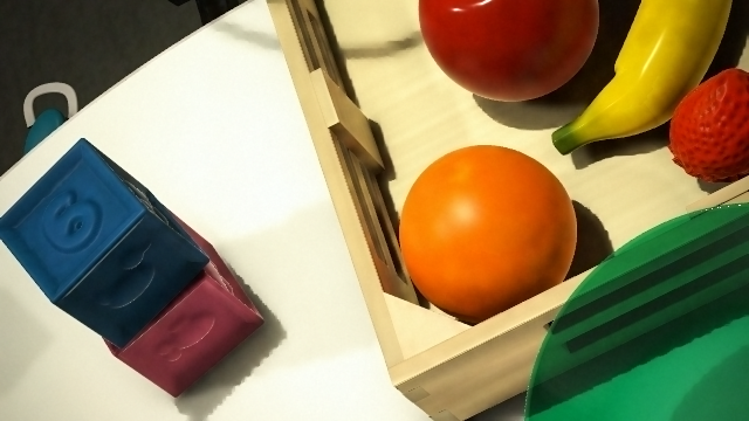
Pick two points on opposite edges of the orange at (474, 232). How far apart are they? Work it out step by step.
Actual span ≈ 7.1 cm
Edges: (406, 267), (564, 188)
Span in pixels = sqrt((564 - 406)^2 + (267 - 188)^2) = 177 px
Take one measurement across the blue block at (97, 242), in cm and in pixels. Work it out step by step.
Actual span ≈ 7.5 cm
Edges: (36, 181), (163, 308)
Span in pixels = sqrt((163 - 36)^2 + (308 - 181)^2) = 180 px
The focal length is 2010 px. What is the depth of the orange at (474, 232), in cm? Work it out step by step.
Distance from the camera = focal length * actual span / span in pixels = 2010 * 7.1 / 177 = 80.6 cm
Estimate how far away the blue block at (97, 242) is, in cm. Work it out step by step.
Distance from the camera = focal length * actual span / span in pixels = 2010 * 7.5 / 180 = 83.8 cm
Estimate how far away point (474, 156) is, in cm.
80.4
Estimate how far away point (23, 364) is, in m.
0.941
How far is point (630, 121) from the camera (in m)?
0.826
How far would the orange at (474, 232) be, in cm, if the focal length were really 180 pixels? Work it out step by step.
Distance from the camera = focal length * actual span / span in pixels = 180 * 7.1 / 177 = 7.2 cm
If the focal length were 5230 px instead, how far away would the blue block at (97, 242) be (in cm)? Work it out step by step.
Distance from the camera = focal length * actual span / span in pixels = 5230 * 7.5 / 180 = 217.9 cm
